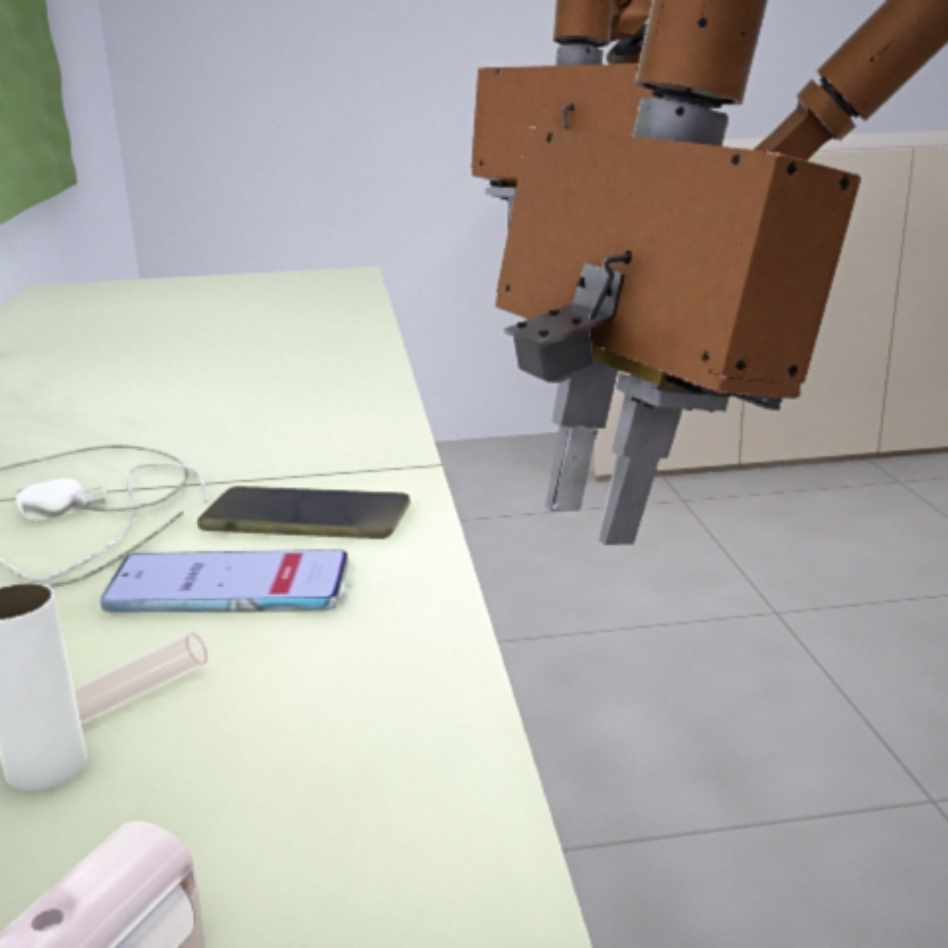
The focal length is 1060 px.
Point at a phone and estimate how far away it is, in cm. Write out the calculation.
Position in the image: (155, 577)
Opposite edges: (110, 580), (343, 580)
Apparent span = 343 - 110 = 233 px
Actual span ≈ 16.6 cm
Depth = focal length × actual span / apparent span = 1060 × 16.6 / 233 = 75.5 cm
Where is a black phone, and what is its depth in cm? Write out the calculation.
Position in the image: (301, 518)
Opposite edges: (207, 508), (402, 516)
Apparent span = √((402 - 207)² + (516 - 508)²) = 195 px
Actual span ≈ 16.4 cm
Depth = focal length × actual span / apparent span = 1060 × 16.4 / 195 = 89.1 cm
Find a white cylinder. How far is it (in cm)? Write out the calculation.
Position in the image: (8, 660)
Opposite edges: (6, 585), (53, 785)
Apparent span = √((53 - 6)² + (785 - 585)²) = 205 px
Actual span ≈ 10.7 cm
Depth = focal length × actual span / apparent span = 1060 × 10.7 / 205 = 55.3 cm
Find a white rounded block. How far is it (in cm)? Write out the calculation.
Position in the image: (34, 508)
Opposite edges: (18, 506), (102, 487)
Apparent span = √((102 - 18)² + (506 - 487)²) = 86 px
Actual span ≈ 6.9 cm
Depth = focal length × actual span / apparent span = 1060 × 6.9 / 86 = 85.0 cm
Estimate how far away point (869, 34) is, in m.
0.935
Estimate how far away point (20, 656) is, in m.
0.523
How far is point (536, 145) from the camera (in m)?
0.470
